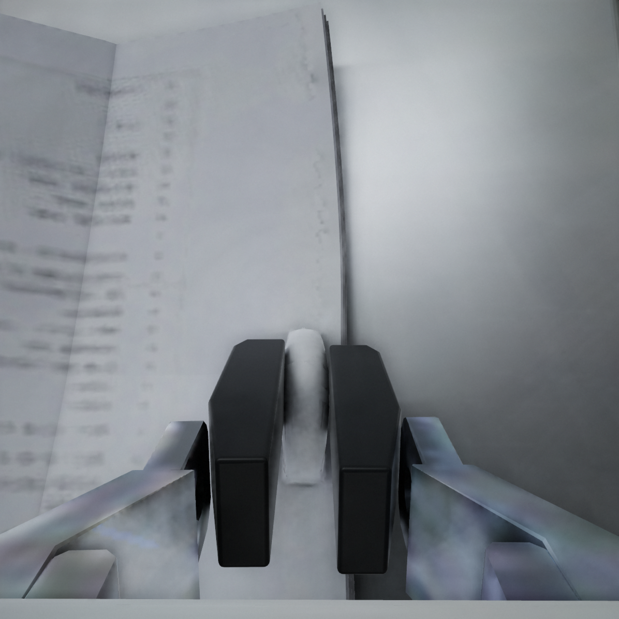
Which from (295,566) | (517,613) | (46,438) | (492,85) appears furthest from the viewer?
(492,85)

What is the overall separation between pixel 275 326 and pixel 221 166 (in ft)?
0.171

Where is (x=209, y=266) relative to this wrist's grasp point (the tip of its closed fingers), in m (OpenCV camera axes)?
(-0.026, -0.026, 0.026)

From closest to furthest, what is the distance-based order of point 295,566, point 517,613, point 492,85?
point 517,613 < point 295,566 < point 492,85

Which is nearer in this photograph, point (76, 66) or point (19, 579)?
point (19, 579)

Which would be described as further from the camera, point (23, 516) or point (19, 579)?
point (23, 516)

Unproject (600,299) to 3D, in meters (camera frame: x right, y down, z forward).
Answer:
(0.071, -0.002, 0.139)

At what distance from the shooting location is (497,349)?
0.455 feet

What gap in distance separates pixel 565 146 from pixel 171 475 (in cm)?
13.8

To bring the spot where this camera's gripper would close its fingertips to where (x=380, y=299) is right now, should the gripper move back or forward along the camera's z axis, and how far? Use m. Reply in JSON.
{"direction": "forward", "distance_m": 0.018}

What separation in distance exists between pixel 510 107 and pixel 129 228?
0.113 meters

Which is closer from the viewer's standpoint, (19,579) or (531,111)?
(19,579)

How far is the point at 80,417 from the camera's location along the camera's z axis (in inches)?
5.76

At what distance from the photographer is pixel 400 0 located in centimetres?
18.0

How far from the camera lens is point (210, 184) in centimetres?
16.1

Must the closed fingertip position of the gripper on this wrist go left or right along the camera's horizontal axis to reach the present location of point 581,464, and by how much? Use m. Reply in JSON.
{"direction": "right", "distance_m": 0.062}

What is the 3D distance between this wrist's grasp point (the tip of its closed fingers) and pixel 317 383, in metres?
0.011

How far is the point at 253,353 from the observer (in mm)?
115

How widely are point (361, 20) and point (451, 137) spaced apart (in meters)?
0.052

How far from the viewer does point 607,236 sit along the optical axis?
0.474ft

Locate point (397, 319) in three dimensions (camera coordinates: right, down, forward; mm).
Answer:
(22, 3, 144)

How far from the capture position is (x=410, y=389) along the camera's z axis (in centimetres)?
13.8

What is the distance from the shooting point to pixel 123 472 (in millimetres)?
138

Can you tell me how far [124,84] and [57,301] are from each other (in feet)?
0.228

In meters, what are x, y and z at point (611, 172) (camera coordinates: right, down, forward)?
(0.080, -0.036, 0.150)

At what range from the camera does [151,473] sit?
68 millimetres

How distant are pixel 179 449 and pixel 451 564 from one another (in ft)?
0.119
